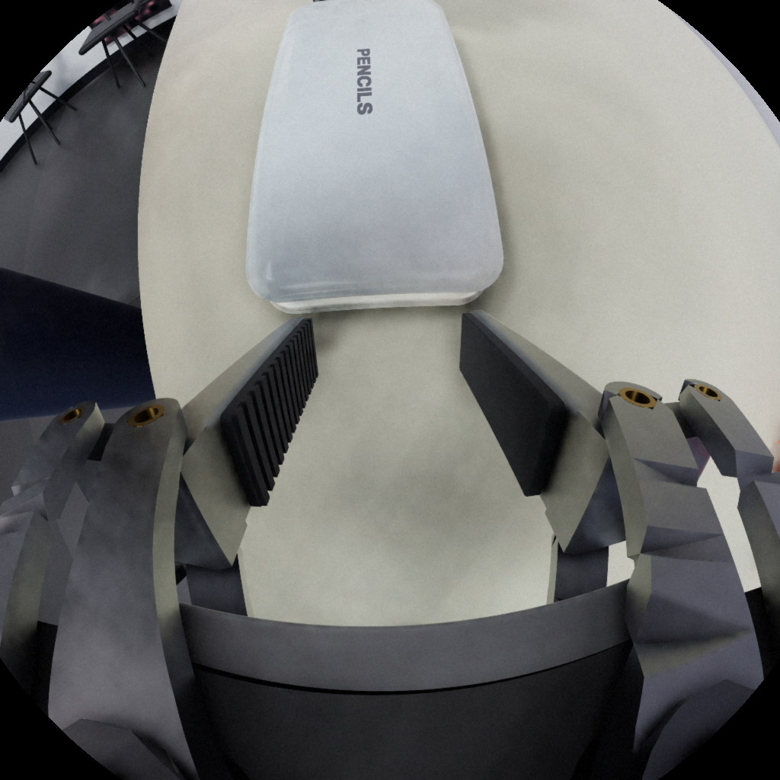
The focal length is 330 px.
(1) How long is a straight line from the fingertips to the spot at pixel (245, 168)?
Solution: My estimate: 113 mm.
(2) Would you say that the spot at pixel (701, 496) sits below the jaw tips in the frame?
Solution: Yes.
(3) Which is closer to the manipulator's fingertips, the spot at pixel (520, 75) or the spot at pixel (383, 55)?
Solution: That's the spot at pixel (383, 55).
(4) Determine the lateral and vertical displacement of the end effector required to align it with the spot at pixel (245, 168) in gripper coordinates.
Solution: Move the gripper 67 mm to the left and 75 mm up.
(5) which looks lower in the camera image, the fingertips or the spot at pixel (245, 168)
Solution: In the camera image, the fingertips appear lower than the spot at pixel (245, 168).
